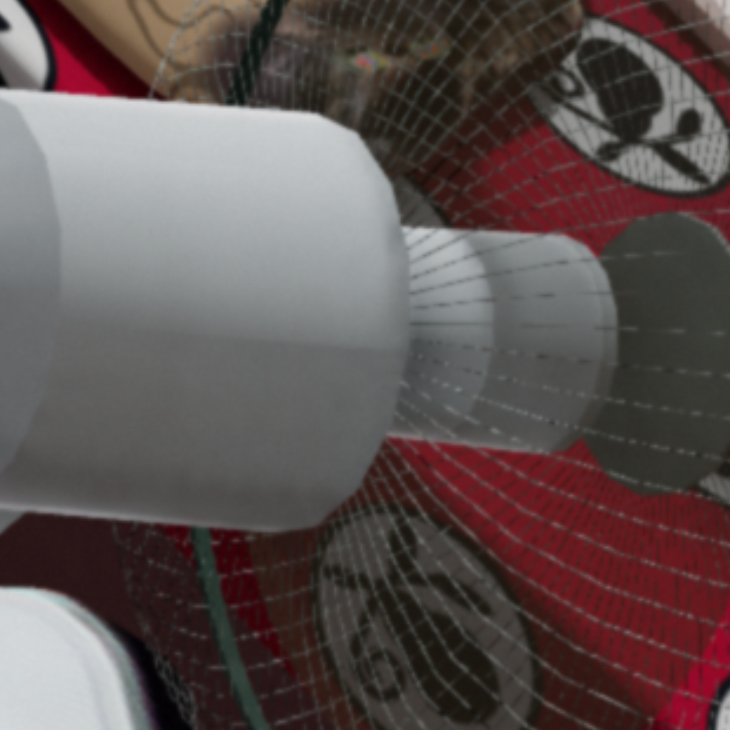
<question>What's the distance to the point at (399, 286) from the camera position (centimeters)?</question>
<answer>107.5 centimetres.</answer>
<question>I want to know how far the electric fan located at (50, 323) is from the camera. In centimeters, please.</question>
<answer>101.8 centimetres.</answer>
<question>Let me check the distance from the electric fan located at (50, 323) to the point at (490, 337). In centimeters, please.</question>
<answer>16.3 centimetres.</answer>
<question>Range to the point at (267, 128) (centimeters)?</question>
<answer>108.6 centimetres.</answer>
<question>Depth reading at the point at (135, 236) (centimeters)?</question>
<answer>103.1 centimetres.</answer>
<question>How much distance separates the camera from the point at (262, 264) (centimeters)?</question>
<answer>105.2 centimetres.</answer>
